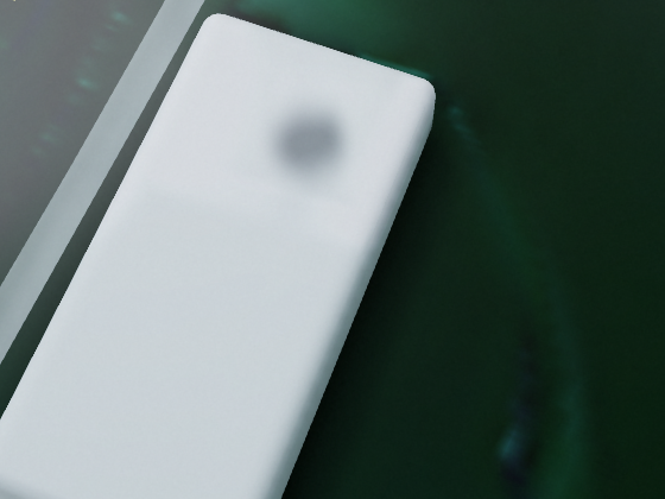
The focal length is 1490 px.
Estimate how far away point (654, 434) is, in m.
0.370
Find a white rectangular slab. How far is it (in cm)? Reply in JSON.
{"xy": [184, 332], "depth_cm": 36.1}
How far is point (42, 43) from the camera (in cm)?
43.4
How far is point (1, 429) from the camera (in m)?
0.352
